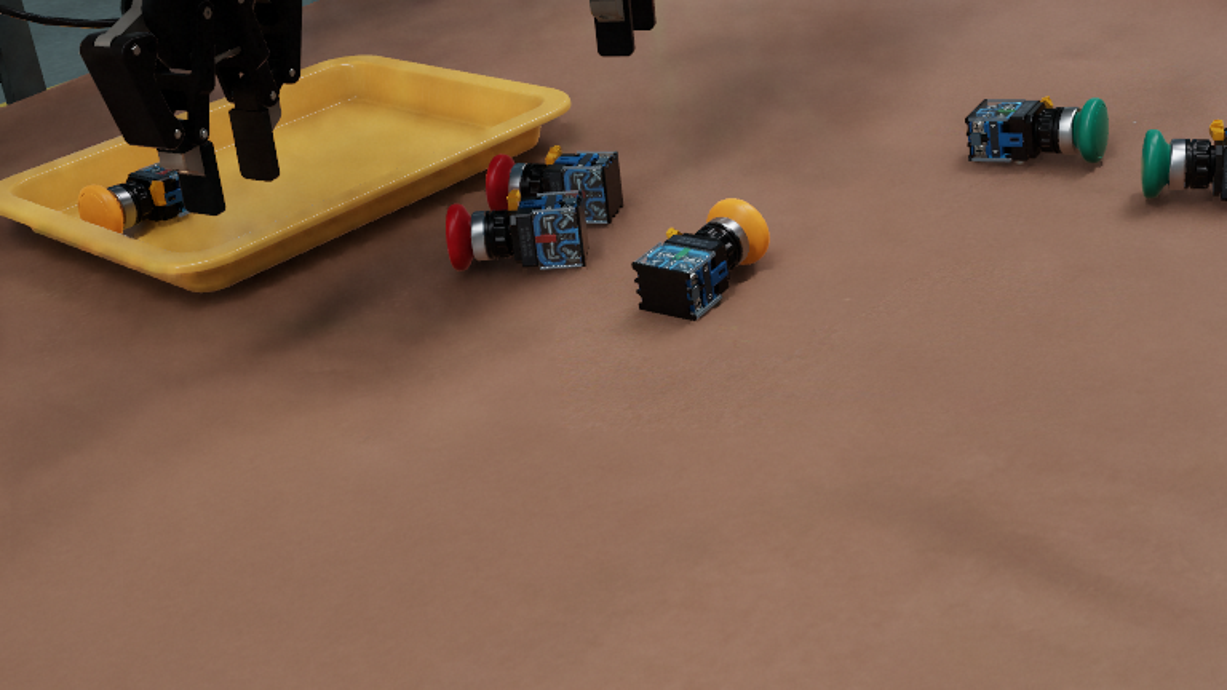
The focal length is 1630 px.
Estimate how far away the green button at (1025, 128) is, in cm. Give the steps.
Physical size ≈ 8.2 cm
Opposite edges: (968, 128), (1108, 129)
Apparent size = √((1108 − 968)² + (129 − 128)²) = 140 px
Depth = focal length × physical size / apparent size = 1630 × 8.2 / 140 = 95.5 cm
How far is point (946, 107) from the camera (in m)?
1.095
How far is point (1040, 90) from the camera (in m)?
1.104
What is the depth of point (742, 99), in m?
1.159
